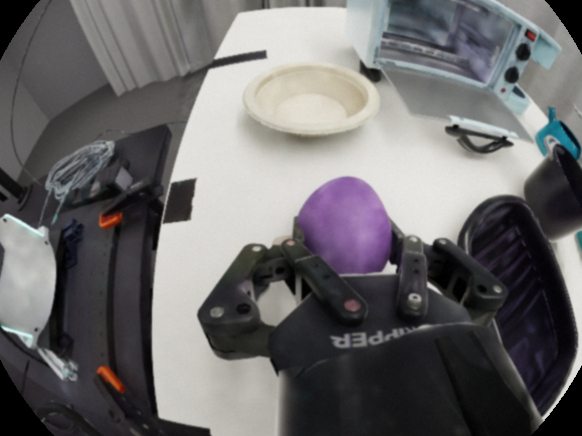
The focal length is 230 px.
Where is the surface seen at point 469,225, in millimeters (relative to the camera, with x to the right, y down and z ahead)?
(154, 8, 153)

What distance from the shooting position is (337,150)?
9.09 inches

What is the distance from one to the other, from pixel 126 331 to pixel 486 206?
401mm

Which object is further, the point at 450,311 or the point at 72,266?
the point at 72,266

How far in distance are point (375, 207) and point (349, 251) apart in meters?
0.033

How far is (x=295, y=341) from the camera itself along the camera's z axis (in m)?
0.068

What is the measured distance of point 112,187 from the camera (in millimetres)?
240

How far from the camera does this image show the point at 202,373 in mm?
140

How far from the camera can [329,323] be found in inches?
2.89

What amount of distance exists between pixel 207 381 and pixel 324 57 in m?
0.486

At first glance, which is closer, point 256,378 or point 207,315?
point 207,315

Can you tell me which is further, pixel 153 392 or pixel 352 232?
pixel 153 392

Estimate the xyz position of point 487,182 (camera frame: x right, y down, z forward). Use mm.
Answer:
(246, -42, 206)

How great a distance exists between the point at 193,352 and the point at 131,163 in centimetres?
31.3

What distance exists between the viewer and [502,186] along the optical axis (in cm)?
20.3

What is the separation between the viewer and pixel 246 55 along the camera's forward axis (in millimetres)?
360

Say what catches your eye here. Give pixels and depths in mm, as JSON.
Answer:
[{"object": "beige bowl", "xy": [316, 96], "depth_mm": 276}, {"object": "light blue oven", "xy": [437, 46], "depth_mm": 326}, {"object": "black saucepan", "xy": [548, 187], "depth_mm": 139}]

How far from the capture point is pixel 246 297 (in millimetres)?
84
